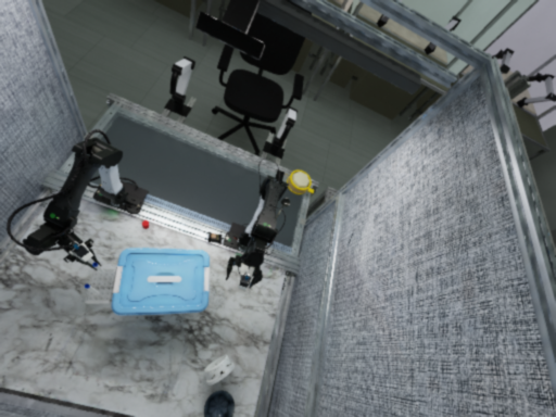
By my estimate, the round yellow-rimmed container at (298, 184) is 1621 millimeters from the camera.
By my estimate, the blue storage box lid at (139, 288) is 1030 millimeters from the camera.
By my estimate, the surface at (351, 316) is 887 millimeters from the camera.
